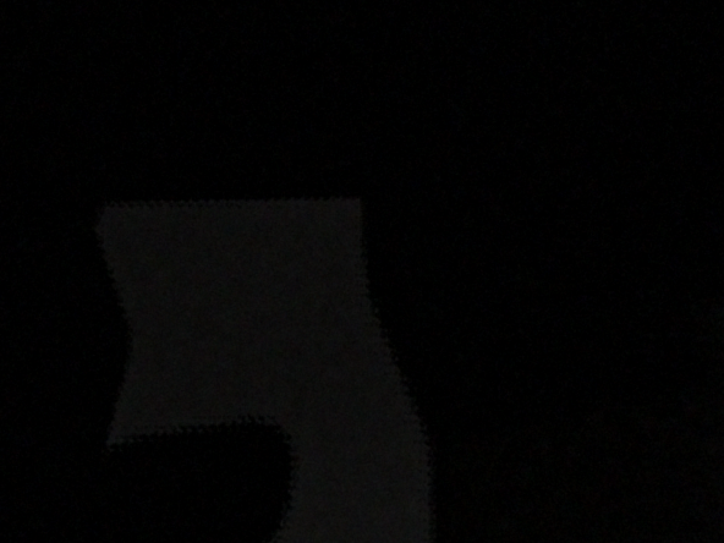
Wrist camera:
From this vantage point, how far off is point (566, 352) (meters)? 0.081 m
how far away is point (99, 312) from the camera in this shot
Answer in meters. 0.080 m
From this vantage point, how far off is point (701, 389) (meters)? 0.083 m
